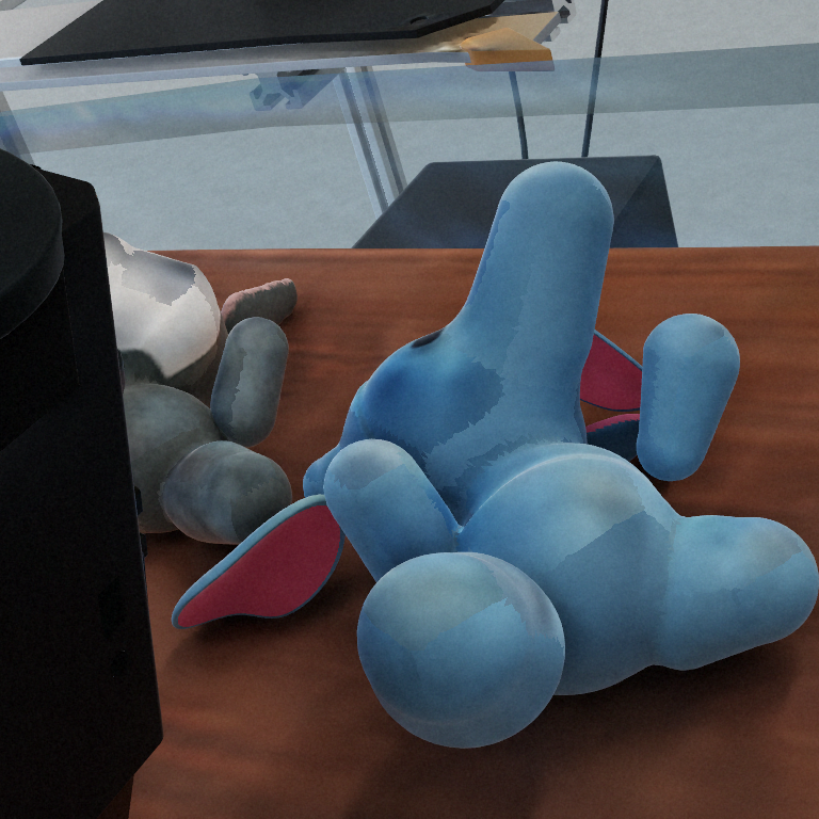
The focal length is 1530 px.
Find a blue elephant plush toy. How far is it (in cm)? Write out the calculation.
Pixel: (491, 479)
Endpoints: (362, 384), (712, 662)
Size in pixels = √((712 − 362)² + (662 − 384)²) = 447 px
Real size ≈ 6.2 cm
Depth = focal length × real size ÷ size in pixels = 1530 × 6.2 ÷ 447 = 21.2 cm
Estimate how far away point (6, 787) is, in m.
0.101
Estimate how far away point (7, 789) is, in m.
0.101
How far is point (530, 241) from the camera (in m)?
0.206
